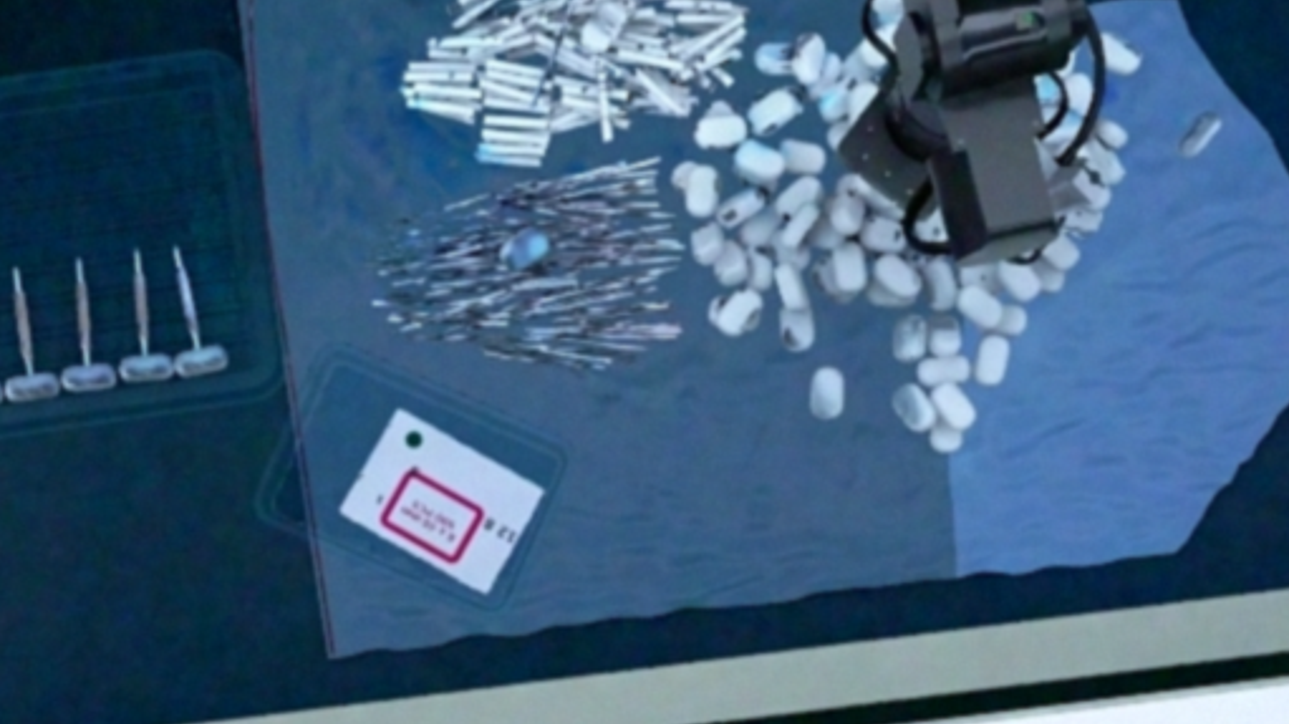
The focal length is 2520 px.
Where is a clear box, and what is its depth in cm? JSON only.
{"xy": [331, 387], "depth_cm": 158.3}
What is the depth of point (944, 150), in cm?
131.6
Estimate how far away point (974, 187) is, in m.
1.29
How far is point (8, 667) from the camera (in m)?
1.57
